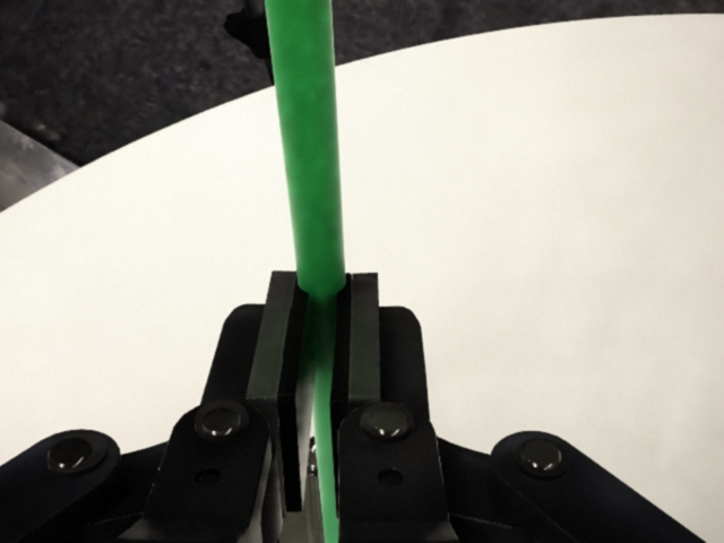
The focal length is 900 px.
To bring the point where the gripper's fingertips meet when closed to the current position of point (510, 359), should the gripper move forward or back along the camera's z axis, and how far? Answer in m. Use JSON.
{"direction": "forward", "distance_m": 0.231}

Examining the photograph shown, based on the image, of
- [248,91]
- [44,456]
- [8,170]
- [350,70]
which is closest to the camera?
[44,456]

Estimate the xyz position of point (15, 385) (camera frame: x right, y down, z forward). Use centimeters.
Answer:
(-15.2, 5.0, 39.4)

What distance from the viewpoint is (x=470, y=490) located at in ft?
0.361

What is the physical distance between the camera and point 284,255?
40.1 cm

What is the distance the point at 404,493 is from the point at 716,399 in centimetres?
31.7

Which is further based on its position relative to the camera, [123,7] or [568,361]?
[123,7]

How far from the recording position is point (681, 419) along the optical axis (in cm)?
38.1

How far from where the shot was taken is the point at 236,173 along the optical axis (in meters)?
0.410

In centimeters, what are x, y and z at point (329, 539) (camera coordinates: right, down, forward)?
(-0.8, 6.6, 22.0)

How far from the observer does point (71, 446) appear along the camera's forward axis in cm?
10.9

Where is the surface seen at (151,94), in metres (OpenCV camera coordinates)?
(-0.283, -0.238, 1.208)

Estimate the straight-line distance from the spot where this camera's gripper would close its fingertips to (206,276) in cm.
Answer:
25.1

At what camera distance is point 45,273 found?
15.88 inches

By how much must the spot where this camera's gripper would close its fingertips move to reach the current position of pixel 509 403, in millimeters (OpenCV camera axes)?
(70, 47, 227)

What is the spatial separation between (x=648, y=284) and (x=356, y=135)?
0.482 feet

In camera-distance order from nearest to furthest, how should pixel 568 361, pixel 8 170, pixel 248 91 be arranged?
pixel 568 361
pixel 8 170
pixel 248 91

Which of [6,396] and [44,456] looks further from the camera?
[6,396]

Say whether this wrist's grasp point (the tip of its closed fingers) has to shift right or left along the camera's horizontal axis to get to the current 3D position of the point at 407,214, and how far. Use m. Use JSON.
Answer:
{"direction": "right", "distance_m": 0.027}

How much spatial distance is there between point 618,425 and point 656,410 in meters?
0.018

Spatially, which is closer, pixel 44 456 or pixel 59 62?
pixel 44 456

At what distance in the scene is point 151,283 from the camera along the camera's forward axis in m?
0.401

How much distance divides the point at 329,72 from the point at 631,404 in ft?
1.006

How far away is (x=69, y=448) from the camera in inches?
4.26

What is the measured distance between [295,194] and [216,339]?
275mm

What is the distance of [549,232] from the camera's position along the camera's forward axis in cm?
39.9

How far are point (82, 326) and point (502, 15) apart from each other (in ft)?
3.116
